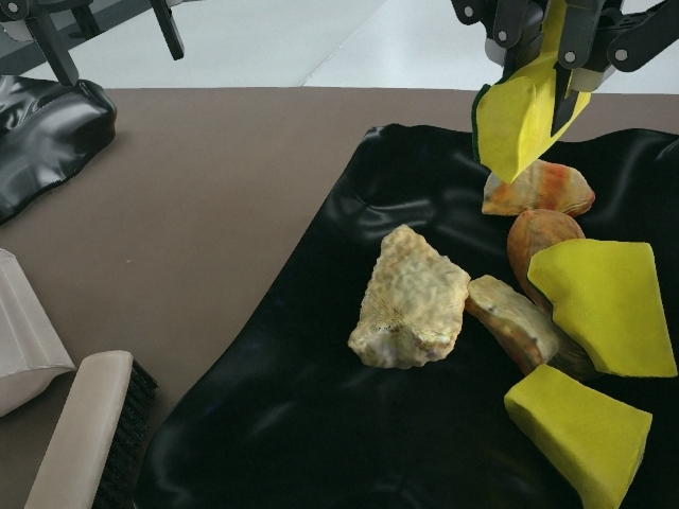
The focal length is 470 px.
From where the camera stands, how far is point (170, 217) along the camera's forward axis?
0.53m

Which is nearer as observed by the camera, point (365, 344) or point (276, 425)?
point (276, 425)

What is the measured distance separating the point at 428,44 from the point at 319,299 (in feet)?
2.17

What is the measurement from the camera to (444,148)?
1.250ft

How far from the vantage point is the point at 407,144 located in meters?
0.39

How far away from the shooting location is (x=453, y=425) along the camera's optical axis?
218mm

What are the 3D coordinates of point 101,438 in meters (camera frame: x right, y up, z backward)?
(-0.143, -0.110, -0.283)

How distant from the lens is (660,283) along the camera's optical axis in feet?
0.92

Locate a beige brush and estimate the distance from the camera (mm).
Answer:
[81, 454], 276 mm

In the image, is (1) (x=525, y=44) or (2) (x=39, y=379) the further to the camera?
(2) (x=39, y=379)

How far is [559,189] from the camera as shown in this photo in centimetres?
31.6

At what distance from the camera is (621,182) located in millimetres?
330

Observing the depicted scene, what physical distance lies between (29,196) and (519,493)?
0.64 metres

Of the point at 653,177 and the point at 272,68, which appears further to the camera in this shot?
the point at 272,68

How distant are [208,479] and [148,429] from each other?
16.6 cm

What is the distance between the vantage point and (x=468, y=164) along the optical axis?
37.5 centimetres

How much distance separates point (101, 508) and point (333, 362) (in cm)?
16.6

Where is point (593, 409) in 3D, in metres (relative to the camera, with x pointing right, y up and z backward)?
(0.118, -0.072, -0.219)

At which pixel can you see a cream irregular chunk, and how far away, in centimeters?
[405,330], 24.1 centimeters
